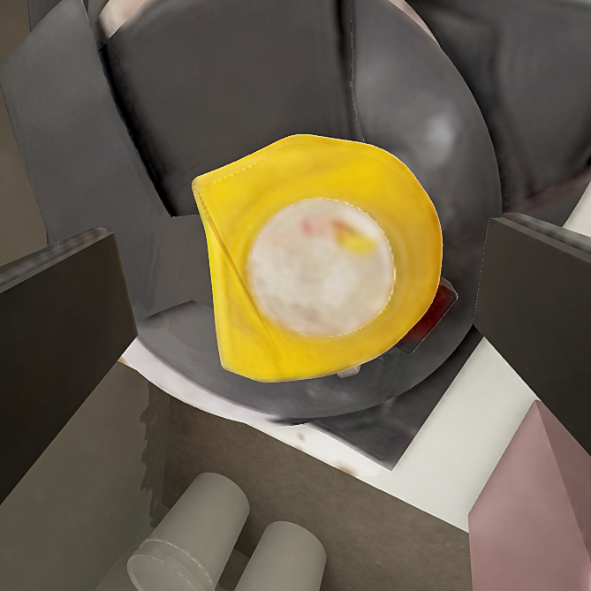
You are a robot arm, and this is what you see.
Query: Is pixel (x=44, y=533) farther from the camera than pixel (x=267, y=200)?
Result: Yes.
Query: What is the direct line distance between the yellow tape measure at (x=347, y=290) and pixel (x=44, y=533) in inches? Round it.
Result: Just about 52 inches.
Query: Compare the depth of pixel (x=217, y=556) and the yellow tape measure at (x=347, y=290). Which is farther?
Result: Pixel (x=217, y=556) lies farther out.
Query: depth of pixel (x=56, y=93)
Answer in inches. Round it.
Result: It's 7 inches away.
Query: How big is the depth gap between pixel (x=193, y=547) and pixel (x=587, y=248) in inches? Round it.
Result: About 48 inches further away.
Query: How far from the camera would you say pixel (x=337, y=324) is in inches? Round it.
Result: Roughly 5 inches.
